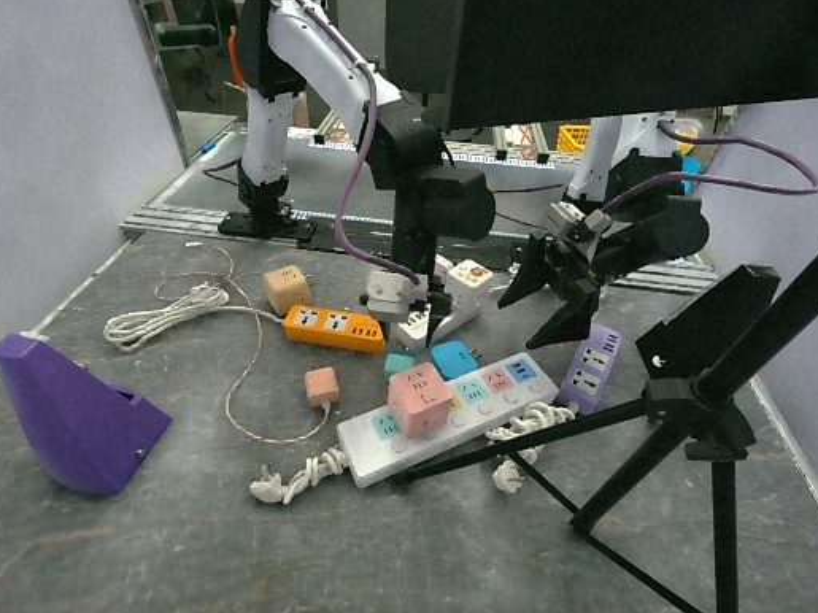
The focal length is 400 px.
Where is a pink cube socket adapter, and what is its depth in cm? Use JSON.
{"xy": [415, 388], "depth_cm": 48.2}
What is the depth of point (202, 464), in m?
0.496
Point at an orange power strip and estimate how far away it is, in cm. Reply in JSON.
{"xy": [304, 326], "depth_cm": 62.4}
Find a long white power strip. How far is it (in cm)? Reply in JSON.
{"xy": [501, 393], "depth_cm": 54.9}
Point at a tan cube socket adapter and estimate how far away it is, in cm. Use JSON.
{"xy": [294, 285], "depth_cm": 65.4}
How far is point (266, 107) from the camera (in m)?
0.572
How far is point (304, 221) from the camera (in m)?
0.865
